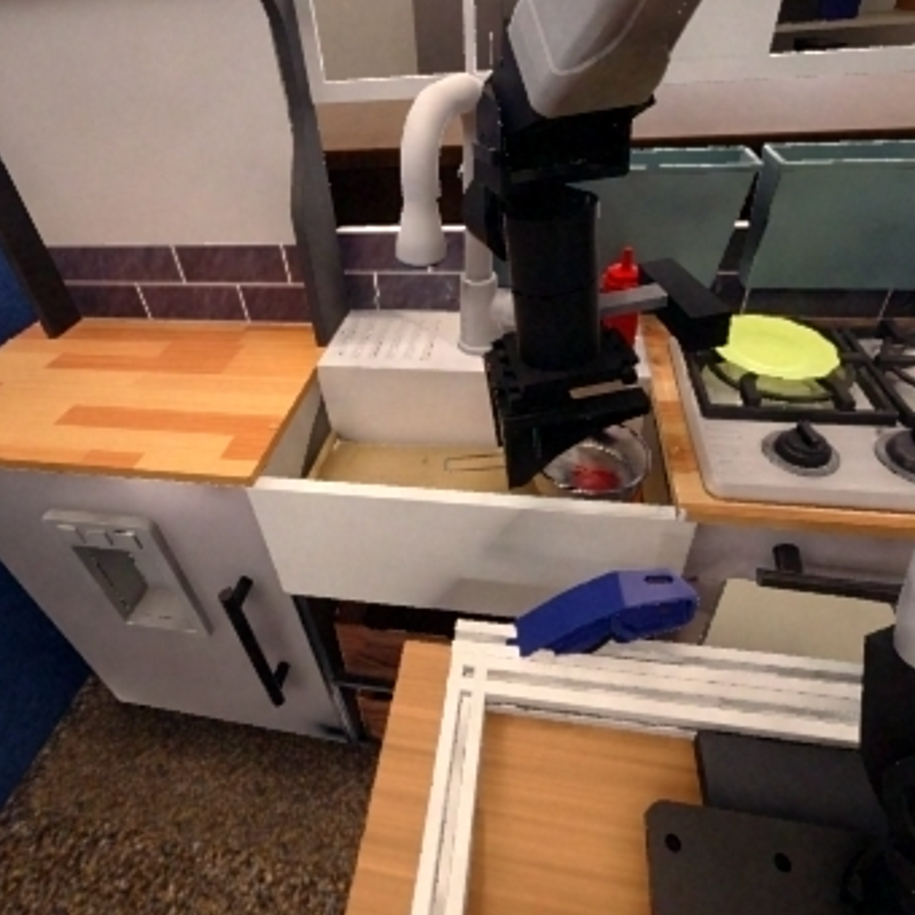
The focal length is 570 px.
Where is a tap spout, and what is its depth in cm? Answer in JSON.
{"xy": [423, 138], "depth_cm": 36.8}
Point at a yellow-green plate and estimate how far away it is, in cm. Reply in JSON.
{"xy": [784, 337], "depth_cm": 49.1}
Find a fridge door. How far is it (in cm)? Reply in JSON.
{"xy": [189, 574], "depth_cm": 56.7}
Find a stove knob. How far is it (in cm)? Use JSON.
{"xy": [795, 450], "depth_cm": 39.6}
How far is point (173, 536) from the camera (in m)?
0.53
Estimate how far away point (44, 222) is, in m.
0.62
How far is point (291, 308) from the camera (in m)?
0.64
